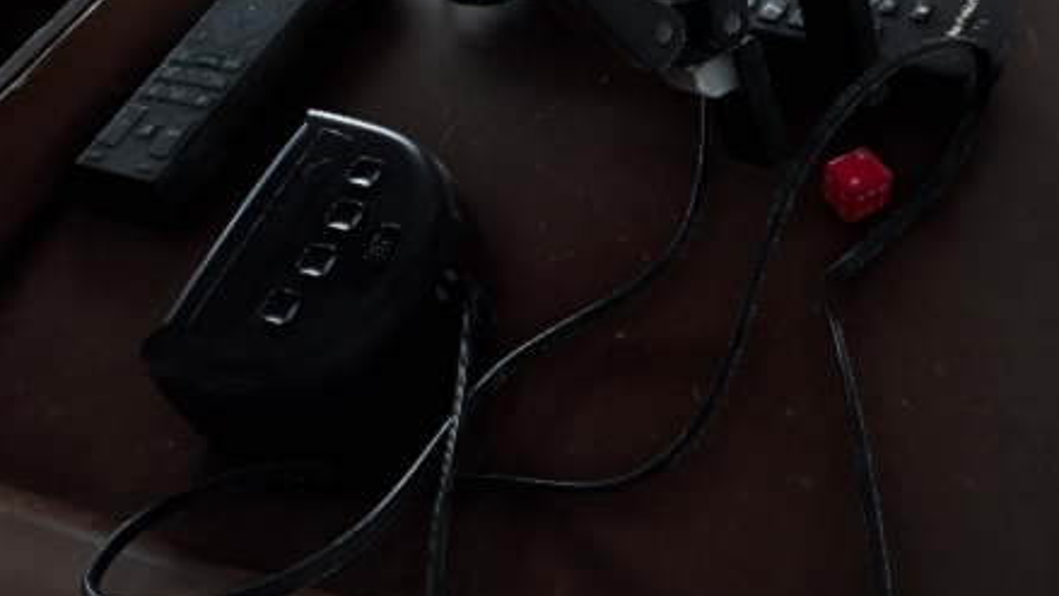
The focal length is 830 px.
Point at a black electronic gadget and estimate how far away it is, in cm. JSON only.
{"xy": [343, 211], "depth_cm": 22.3}
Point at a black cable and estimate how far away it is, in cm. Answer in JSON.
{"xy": [102, 558], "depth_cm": 17.1}
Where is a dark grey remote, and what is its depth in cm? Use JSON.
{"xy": [213, 68], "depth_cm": 30.6}
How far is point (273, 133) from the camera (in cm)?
31.0
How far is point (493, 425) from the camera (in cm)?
22.1
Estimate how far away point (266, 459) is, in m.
0.226
